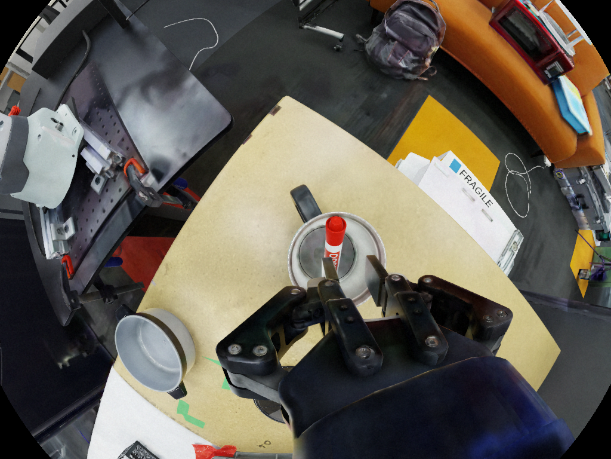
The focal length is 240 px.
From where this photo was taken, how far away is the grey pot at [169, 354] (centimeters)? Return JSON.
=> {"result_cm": 30.1}
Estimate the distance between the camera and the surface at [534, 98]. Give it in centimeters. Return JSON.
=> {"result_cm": 66.7}
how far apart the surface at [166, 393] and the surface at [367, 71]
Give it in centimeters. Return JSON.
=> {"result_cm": 151.9}
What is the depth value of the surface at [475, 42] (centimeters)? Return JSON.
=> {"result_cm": 68.6}
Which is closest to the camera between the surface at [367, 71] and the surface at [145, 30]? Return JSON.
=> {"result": "surface at [145, 30]"}
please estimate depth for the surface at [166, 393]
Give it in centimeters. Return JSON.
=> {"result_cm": 30.2}
